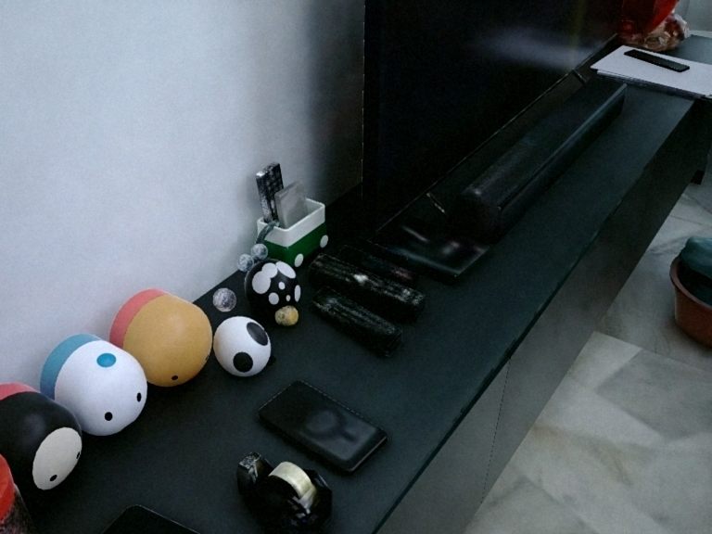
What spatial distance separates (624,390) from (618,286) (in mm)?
277

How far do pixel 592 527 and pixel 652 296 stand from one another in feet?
2.791

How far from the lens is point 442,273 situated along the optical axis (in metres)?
1.187

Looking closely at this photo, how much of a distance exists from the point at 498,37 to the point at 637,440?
3.085 ft

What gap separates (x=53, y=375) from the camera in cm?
87.9

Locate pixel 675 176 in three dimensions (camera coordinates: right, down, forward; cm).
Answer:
(81.6, -23.1, 193.5)

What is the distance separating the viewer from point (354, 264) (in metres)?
1.201

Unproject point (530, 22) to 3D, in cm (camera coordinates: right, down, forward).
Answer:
(34.1, -47.6, 147.6)

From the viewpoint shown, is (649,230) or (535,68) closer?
(535,68)

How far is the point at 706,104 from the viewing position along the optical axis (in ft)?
6.614

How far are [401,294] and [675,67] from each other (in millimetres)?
1220

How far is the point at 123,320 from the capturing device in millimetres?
951

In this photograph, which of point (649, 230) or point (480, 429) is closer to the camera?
point (480, 429)

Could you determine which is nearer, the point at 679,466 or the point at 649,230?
the point at 679,466

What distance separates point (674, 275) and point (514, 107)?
2.419 ft

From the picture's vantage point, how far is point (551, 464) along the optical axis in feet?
5.355

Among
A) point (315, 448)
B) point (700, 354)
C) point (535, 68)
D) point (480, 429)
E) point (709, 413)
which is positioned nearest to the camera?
point (315, 448)

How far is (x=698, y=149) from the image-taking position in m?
2.150

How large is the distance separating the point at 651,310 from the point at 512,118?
832 millimetres

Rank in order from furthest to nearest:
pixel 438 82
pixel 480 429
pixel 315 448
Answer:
1. pixel 438 82
2. pixel 480 429
3. pixel 315 448

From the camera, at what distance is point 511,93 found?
1.509 metres

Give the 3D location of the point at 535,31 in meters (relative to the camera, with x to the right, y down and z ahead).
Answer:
(0.358, -0.471, 1.512)

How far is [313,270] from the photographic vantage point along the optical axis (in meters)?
1.173
